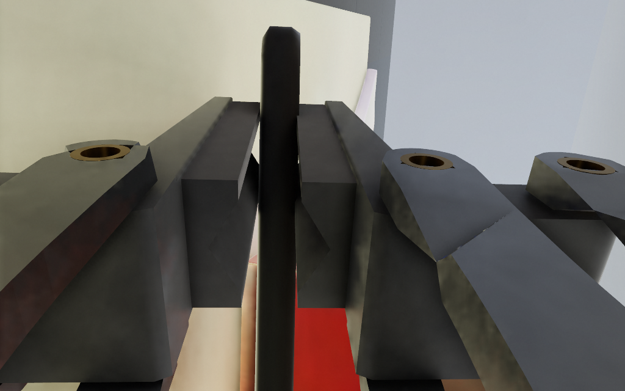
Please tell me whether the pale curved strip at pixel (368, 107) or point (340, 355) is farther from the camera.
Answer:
the pale curved strip at pixel (368, 107)
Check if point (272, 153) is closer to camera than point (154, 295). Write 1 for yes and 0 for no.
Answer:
0
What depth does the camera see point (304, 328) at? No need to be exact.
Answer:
9 inches
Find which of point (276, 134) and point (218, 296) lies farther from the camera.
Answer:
point (276, 134)
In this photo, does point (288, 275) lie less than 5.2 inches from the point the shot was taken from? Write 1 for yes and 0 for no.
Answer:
1
